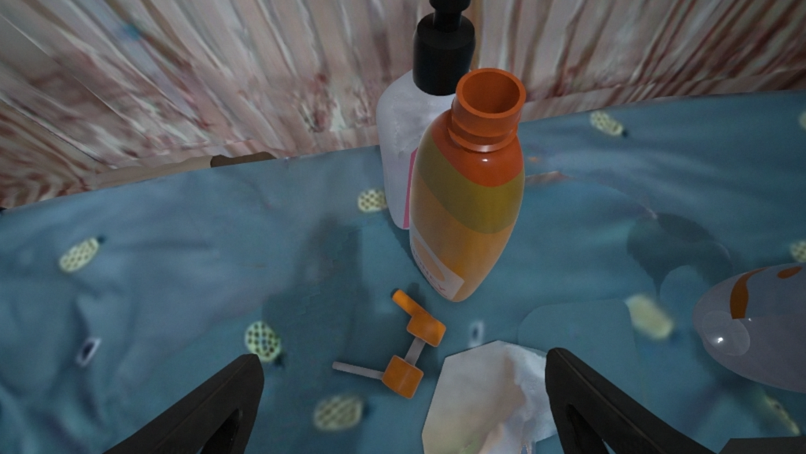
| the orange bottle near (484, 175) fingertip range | 7.5 centimeters |
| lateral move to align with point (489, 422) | right: 7.3 centimeters |
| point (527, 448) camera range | 24.3 centimeters |
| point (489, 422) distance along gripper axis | 8.3 centimeters |
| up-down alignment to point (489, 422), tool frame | down: 17.7 centimeters |
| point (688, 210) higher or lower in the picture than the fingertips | higher |
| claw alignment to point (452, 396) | right: 4.3 centimeters / down: 16.6 centimeters |
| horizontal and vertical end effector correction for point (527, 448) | right: 10.2 centimeters / down: 18.7 centimeters |
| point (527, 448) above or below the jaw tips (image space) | below |
